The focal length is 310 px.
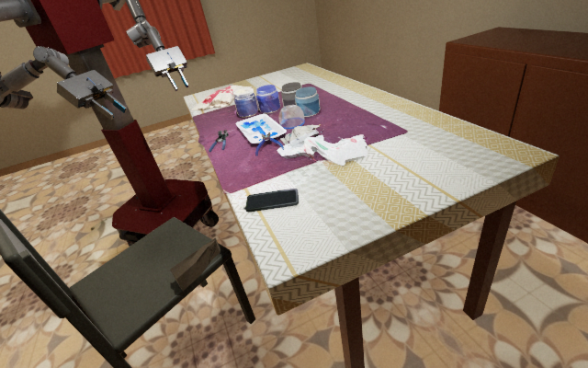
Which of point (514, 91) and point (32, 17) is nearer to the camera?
point (32, 17)

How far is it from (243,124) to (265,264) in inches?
33.91

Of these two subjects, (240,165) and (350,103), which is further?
(350,103)

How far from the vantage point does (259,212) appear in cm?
91.7

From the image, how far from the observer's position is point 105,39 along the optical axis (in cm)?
149.6

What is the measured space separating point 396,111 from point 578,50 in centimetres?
95.2

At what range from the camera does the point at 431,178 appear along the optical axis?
921 mm

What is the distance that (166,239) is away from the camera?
139.8 centimetres

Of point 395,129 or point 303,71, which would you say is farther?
point 303,71

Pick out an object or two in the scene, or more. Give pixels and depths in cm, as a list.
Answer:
- printed paper napkin [344,149]: 111.2 cm
- black phone [279,200]: 93.1 cm
- grey rag [297,133]: 126.1 cm
- dark teal jar [311,99]: 139.9 cm
- white foam tray [274,127]: 138.3 cm

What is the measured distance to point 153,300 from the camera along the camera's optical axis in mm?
1128

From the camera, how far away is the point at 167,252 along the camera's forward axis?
4.353ft

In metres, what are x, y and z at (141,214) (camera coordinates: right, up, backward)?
(-0.924, -0.187, -1.903)

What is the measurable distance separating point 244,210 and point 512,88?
1605mm

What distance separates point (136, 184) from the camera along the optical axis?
6.018ft

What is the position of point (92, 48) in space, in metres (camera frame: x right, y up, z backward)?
(-0.937, 0.629, -1.454)

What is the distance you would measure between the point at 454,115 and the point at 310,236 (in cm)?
173.6

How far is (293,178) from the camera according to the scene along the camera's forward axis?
1035 millimetres
